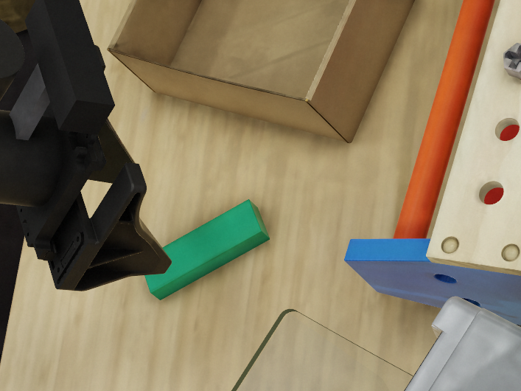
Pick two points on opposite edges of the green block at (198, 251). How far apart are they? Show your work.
Actual span: about 9.2 cm
Edges: (146, 281), (261, 217)
Span in pixels = sqrt((261 - 146)^2 + (281 - 217)^2) = 132 px
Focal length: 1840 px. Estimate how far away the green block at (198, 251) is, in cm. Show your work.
Depth = focal length * actual span / span in pixels = 1840 * 9.2 / 132 = 128.2 cm
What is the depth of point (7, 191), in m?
1.108
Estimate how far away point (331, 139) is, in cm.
126.8
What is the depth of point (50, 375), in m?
1.295
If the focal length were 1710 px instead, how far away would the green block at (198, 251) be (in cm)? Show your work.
Depth = focal length * actual span / span in pixels = 1710 * 9.2 / 132 = 119.2 cm
